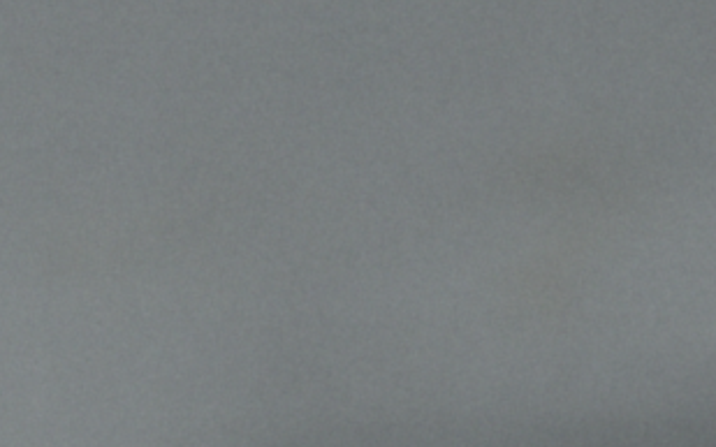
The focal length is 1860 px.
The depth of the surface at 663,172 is 19.4 centimeters.
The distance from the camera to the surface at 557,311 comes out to 18.9 centimeters.
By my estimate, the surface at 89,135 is 19.0 centimeters from the camera.
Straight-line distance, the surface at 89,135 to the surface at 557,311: 5.1 centimeters.
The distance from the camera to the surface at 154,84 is 19.3 centimeters.
